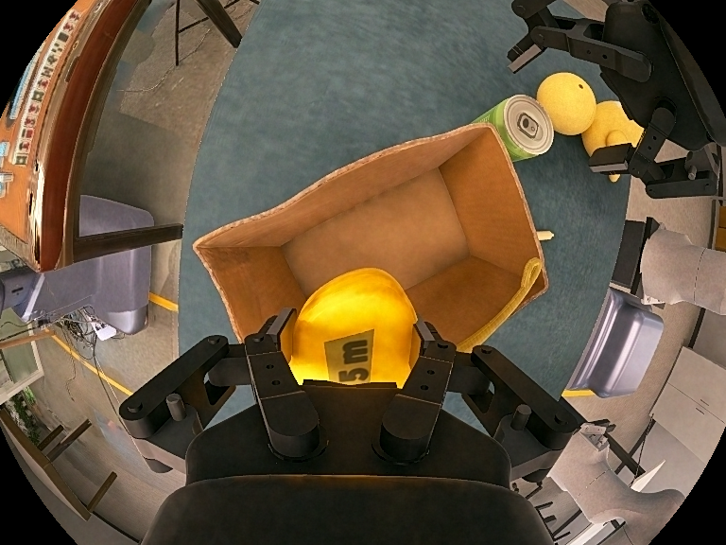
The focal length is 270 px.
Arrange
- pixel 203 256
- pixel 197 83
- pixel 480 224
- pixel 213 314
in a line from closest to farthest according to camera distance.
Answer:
pixel 203 256 → pixel 480 224 → pixel 213 314 → pixel 197 83

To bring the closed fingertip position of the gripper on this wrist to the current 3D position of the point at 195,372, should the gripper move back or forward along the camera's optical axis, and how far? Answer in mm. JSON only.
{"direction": "back", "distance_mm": 75}

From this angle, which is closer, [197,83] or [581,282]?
[581,282]

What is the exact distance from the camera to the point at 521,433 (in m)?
0.063

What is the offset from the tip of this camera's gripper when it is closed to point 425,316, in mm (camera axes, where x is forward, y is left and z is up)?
(104, -68, -11)

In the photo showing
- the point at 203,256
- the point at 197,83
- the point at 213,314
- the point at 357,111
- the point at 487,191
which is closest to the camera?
the point at 203,256

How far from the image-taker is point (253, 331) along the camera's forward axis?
0.668 ft

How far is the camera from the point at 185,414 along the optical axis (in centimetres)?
6.3

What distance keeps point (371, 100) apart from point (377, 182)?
0.464 feet

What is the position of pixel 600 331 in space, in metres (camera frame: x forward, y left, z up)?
(0.441, -0.541, -0.134)

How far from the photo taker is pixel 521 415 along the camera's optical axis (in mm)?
64

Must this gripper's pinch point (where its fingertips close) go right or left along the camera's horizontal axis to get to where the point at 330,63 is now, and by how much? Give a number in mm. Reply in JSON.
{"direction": "left", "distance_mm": 35}

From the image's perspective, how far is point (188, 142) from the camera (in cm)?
94.6

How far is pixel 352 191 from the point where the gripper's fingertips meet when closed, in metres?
0.130

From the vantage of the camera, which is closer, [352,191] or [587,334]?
[352,191]

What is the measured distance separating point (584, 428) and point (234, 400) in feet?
2.494

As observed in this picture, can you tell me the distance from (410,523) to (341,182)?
0.626ft

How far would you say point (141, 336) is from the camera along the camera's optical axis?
3.702 feet

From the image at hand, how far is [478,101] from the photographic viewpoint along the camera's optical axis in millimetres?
294

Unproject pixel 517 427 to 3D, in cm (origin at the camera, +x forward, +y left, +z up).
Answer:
(6.5, -4.8, -4.8)

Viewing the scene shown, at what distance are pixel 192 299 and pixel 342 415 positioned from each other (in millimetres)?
358

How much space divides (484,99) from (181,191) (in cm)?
121.1

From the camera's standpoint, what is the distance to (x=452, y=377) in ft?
0.340

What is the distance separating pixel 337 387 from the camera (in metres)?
0.080

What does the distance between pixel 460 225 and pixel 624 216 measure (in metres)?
0.373

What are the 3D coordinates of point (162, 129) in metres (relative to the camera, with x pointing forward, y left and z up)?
(0.917, 0.956, 0.682)

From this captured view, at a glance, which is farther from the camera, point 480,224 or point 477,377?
point 480,224
